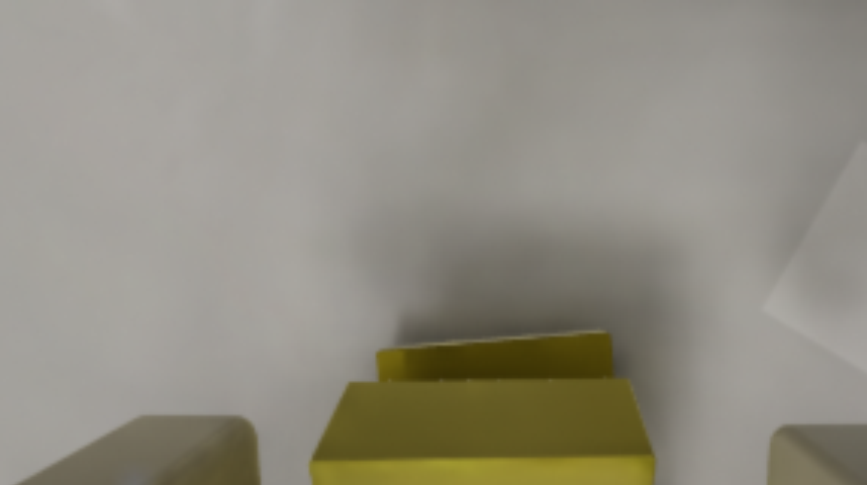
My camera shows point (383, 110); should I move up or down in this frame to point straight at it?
up
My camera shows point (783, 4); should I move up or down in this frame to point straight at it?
up
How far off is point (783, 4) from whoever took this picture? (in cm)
13.0
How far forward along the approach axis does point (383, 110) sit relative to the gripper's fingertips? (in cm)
5.1
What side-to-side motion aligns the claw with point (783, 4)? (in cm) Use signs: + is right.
+6.2
